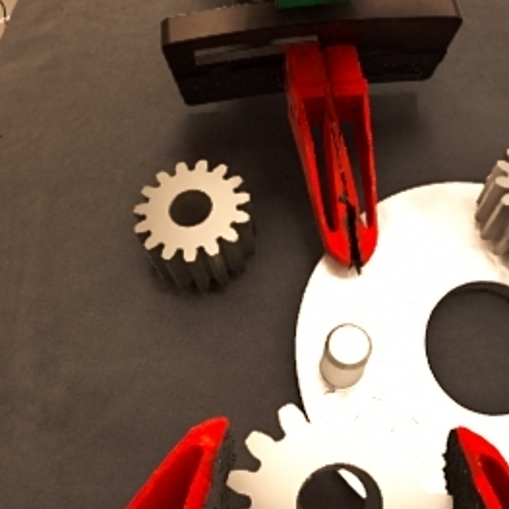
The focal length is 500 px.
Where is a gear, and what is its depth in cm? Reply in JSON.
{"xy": [198, 240], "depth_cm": 16.4}
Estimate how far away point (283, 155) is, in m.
0.208
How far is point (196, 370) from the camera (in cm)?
17.4
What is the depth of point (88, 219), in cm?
19.7
